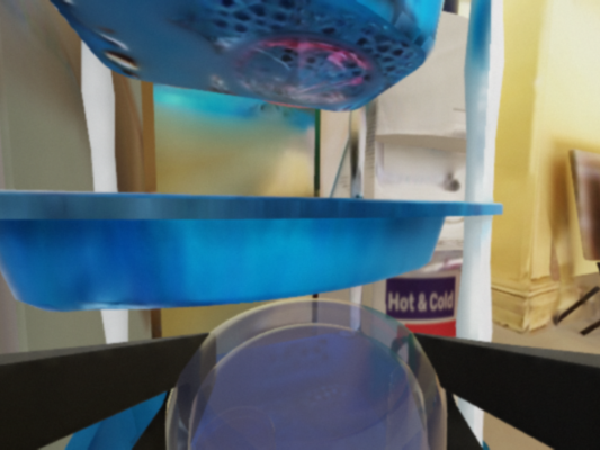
Question: Using depth, how far is the spot at pixel (323, 180) from the spot at pixel (68, 294)?
Answer: Looks like 61.9 cm.

Question: So is the spot at pixel (426, 38) further from the camera than 43 cm, would you say? (yes/no)
Answer: no

Question: The spot at pixel (441, 174) vs the spot at pixel (151, 242), which is nearer the lens?
Answer: The spot at pixel (151, 242) is nearer the lens.

Question: Relative to the spot at pixel (68, 294), how far back does the spot at pixel (323, 180) sit?
Answer: 56.2 cm, approximately.

Question: Compute the norm of the vector from the spot at pixel (441, 174) to the spot at pixel (426, 38).
Answer: The distance is about 42.1 cm.

Question: Can you tell if the spot at pixel (414, 208) is closer to the camera than the spot at pixel (80, 212)? (yes/no)
Answer: no

Question: I'm wondering how far the spot at pixel (80, 212) is from the spot at pixel (151, 242).
Answer: It's about 4.3 cm.

